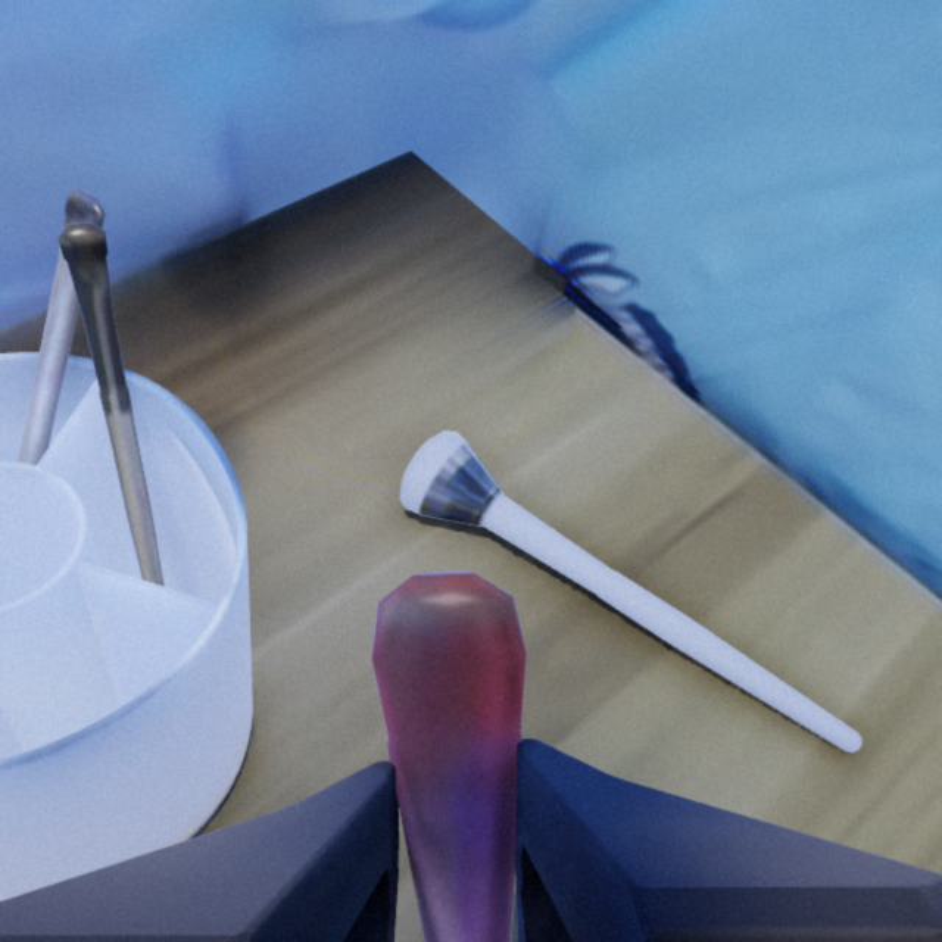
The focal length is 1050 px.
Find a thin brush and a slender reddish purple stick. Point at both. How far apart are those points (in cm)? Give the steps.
Thin brush: pixel (100, 321), depth ~ 27.2 cm
Slender reddish purple stick: pixel (439, 692), depth ~ 12.2 cm
Offset in the image plane ~ 11.2 cm
Depth offset = 27.2 - 12.2 = 15.0 cm
Total distance = sqrt(offset in the image plane**2 + depth offset**2) = sqrt(11.2**2 + 15.0**2) = 18.7 cm
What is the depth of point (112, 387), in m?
0.28
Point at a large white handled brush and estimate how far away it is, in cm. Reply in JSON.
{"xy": [458, 490], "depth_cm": 38.2}
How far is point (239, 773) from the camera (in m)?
0.33
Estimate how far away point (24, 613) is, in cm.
24.6
